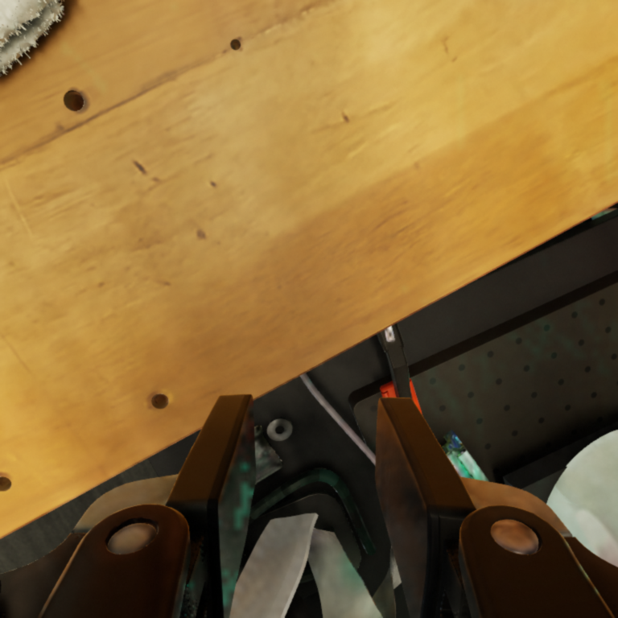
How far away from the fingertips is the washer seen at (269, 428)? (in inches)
9.3
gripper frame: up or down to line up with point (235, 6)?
up
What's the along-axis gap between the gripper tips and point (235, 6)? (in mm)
108
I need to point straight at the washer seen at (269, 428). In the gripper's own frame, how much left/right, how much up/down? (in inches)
1.2 left; 4.3 down
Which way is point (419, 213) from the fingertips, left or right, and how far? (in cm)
5.2 right
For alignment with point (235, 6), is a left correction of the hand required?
Yes
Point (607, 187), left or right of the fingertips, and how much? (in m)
0.153 right
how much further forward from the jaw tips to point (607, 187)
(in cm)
13.8
